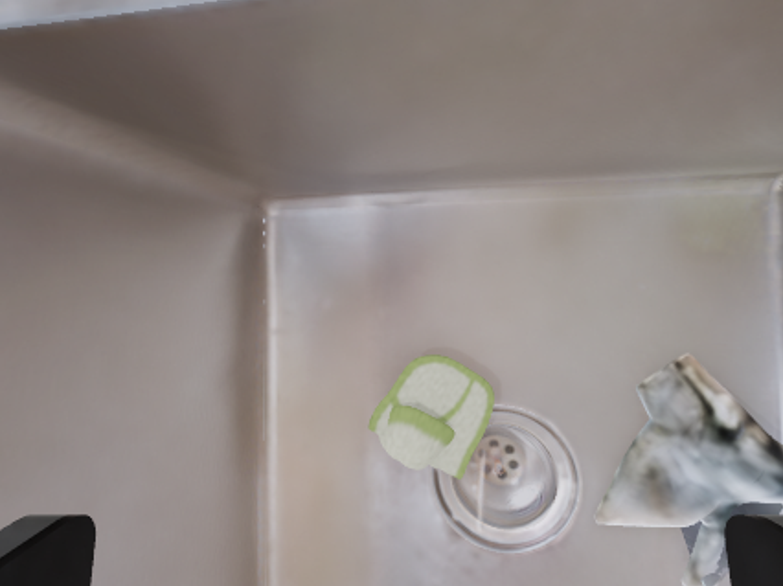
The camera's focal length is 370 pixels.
How far ahead of the fingertips, along the gripper's axis, is the green white scrap @ <442, 423>? Approx. 23.7 cm
Where does the grey cloth @ <690, 425> sit, left or right, with respect to the gripper? Right
Which is in closer range of the fingertips, the spot at pixel <195, 26> or the spot at pixel <339, 241>? The spot at pixel <195, 26>
What lateral offset do the fingertips have to make up to be aligned with the green white scrap @ <442, 423>? Right: 4.7 cm
How much reach is still needed along the approach axis to get level with the grey cloth @ <690, 425>? Approx. 21.8 cm
